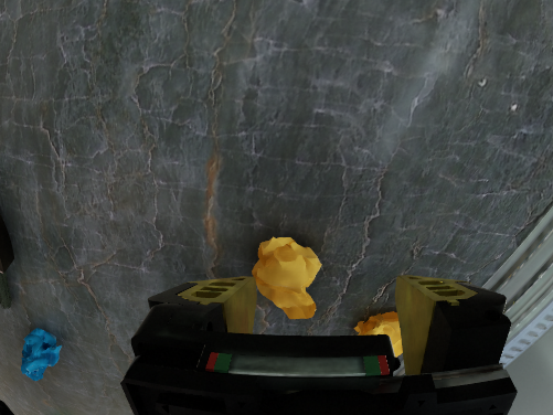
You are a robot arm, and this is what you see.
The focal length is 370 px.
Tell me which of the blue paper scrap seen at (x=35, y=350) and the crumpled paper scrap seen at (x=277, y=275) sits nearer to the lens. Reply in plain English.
Should be the crumpled paper scrap.
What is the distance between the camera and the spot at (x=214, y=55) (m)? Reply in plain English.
0.145 m, roughly.
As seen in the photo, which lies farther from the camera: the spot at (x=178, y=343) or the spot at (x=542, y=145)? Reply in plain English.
Probably the spot at (x=542, y=145).
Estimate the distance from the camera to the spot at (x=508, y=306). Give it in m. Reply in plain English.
The depth is 0.244 m.
